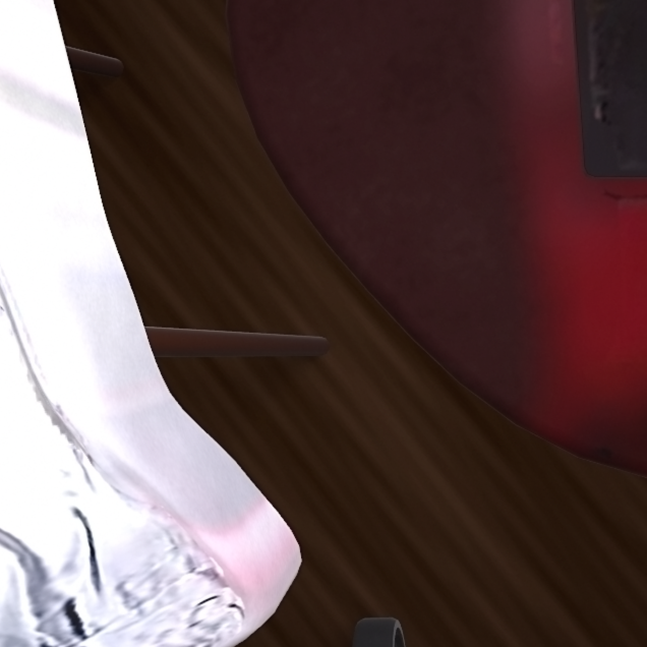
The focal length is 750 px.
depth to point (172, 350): 59.6 centimetres
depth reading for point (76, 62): 84.3 centimetres
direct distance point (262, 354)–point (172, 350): 17.7 centimetres
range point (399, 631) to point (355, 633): 7.5 centimetres
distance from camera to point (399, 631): 88.5 centimetres
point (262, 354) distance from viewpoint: 76.2 centimetres
